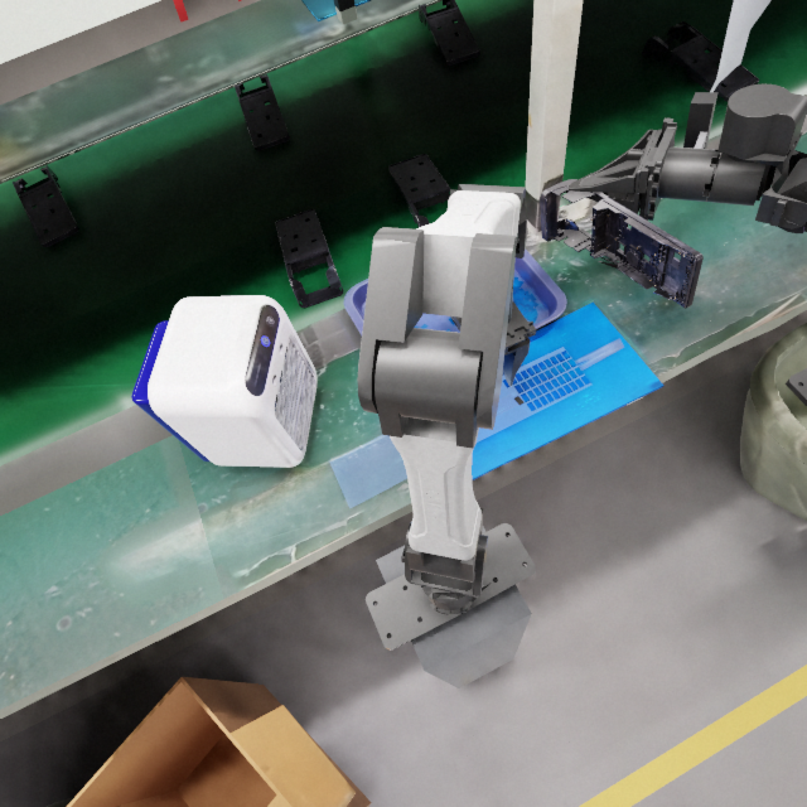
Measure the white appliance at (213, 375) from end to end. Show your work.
Physical size ≈ 23.0 cm
Edges: (142, 363), (315, 392)
Size in pixels = sqrt((315 - 142)^2 + (392 - 363)^2) = 175 px
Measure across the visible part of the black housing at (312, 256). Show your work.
Physical size ≈ 7.6 cm
Edges: (286, 266), (329, 251)
Size in pixels = sqrt((329 - 286)^2 + (266 - 251)^2) = 46 px
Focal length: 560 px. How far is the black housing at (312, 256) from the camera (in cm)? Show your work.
Distance = focal length * physical size / size in pixels = 560 * 7.6 / 46 = 92.5 cm
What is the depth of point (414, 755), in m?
1.219
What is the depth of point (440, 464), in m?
0.421
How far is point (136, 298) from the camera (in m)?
1.016
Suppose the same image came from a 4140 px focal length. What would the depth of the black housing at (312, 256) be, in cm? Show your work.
Distance = focal length * physical size / size in pixels = 4140 * 7.6 / 46 = 684.0 cm
